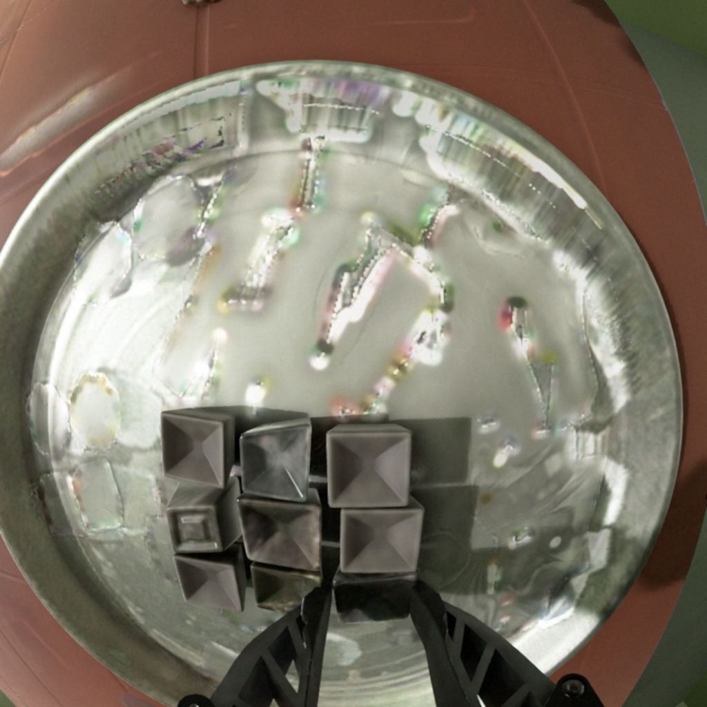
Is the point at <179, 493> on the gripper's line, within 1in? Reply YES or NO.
NO.

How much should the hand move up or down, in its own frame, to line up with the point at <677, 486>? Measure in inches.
Up by 0.7in.

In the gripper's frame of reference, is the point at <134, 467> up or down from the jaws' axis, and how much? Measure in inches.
Up by 1.6in.

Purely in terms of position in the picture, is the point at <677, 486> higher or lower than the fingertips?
Higher.

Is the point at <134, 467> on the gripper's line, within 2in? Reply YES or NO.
NO.

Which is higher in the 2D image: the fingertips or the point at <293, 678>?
The fingertips.

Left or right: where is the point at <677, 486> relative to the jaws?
Right.

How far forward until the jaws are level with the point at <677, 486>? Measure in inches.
~0.7in.

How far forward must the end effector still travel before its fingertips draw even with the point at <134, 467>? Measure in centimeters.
~1.5cm.

